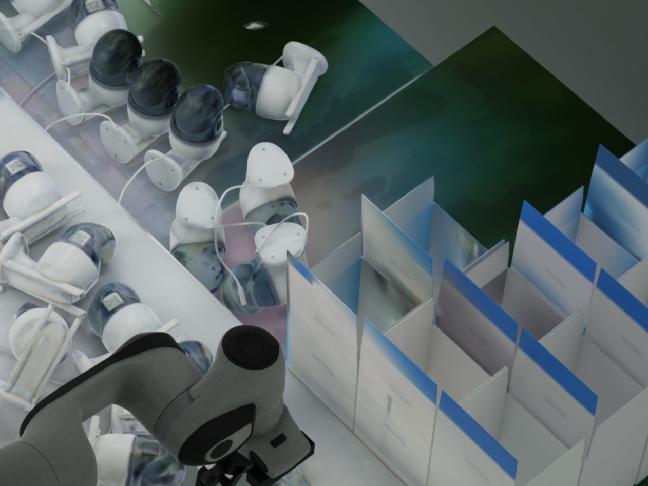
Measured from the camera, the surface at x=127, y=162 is 3.89 m away.
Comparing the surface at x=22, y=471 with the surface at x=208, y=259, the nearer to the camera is the surface at x=22, y=471.
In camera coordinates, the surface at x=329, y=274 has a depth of 3.47 m.
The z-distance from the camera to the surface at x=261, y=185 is 3.71 m.
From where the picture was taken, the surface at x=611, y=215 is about 3.52 m away.
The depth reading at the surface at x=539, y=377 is 3.29 m.
